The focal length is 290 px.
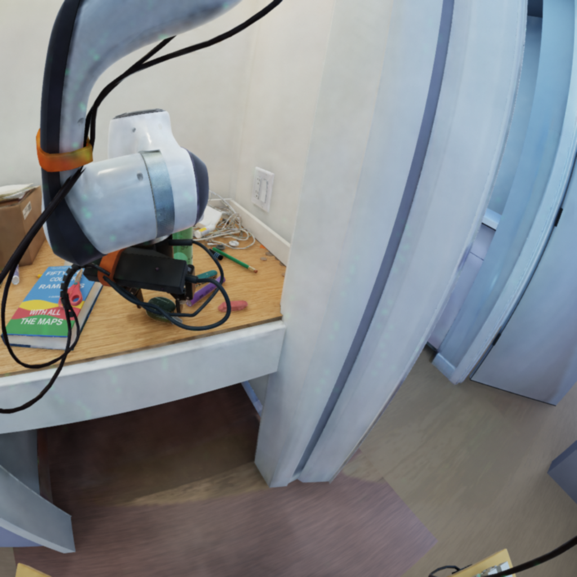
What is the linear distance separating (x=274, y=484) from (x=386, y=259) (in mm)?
884

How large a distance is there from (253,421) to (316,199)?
100.7cm

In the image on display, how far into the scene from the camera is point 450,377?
1.47m

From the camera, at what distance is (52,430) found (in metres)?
0.82

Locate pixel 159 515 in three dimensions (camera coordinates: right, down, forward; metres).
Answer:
(-0.436, 0.767, 0.707)

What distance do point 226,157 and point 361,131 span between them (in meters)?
0.73

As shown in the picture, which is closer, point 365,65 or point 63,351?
point 365,65

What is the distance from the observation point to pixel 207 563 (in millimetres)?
600

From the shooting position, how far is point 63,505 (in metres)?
0.60

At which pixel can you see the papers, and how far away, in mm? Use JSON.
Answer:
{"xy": [18, 195], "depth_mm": 498}

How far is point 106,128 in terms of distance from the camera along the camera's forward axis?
666 mm

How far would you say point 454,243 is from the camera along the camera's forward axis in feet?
1.40

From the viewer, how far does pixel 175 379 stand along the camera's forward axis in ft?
1.61

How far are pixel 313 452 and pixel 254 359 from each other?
0.45 m

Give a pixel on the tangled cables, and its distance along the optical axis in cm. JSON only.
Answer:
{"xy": [227, 214], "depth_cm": 90.7}

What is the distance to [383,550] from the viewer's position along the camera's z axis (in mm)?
691

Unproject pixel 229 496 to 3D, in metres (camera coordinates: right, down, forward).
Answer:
(-0.210, 0.732, 0.831)

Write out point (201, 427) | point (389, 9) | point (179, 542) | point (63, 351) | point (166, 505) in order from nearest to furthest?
point (389, 9) → point (63, 351) → point (179, 542) → point (166, 505) → point (201, 427)

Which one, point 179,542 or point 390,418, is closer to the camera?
point 179,542
